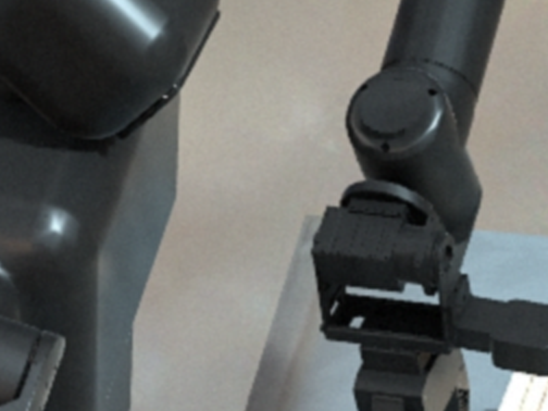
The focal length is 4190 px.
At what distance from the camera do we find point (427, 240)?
9.648 feet

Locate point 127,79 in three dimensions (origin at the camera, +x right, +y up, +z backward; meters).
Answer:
(-0.093, 0.080, -2.669)

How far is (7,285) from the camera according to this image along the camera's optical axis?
2.669 meters

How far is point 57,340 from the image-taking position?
264.1cm

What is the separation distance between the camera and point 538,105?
15.599 feet

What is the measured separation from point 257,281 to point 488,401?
123.0cm

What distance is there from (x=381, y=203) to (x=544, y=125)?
177.6 cm

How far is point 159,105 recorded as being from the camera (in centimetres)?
269.4

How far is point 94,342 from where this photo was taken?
2741 millimetres

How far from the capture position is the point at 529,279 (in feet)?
11.208

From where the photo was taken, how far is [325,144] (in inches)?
185.14

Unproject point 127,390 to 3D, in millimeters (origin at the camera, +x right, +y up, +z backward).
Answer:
(-106, -134, -3031)

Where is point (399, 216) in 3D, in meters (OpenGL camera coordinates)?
(0.088, -0.008, -2.956)

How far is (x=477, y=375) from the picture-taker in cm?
332.4
